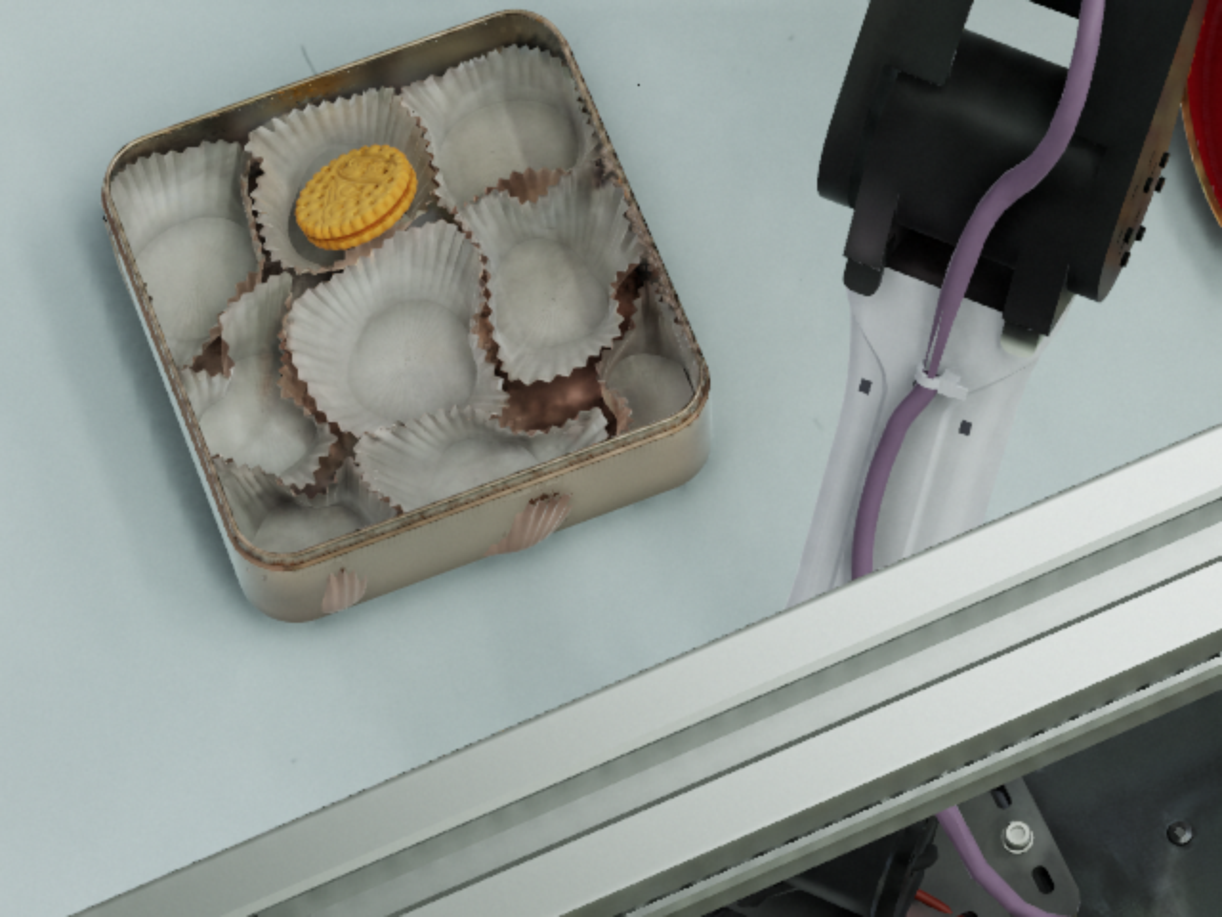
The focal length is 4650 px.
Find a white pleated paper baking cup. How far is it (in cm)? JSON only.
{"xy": [348, 346], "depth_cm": 176.2}
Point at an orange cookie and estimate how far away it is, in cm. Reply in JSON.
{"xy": [335, 199], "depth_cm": 175.9}
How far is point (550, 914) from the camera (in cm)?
66.1
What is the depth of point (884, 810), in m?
0.685
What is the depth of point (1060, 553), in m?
0.679
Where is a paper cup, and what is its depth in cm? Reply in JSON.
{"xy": [590, 253], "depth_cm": 177.1}
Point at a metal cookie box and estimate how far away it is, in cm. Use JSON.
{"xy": [447, 543], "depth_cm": 170.0}
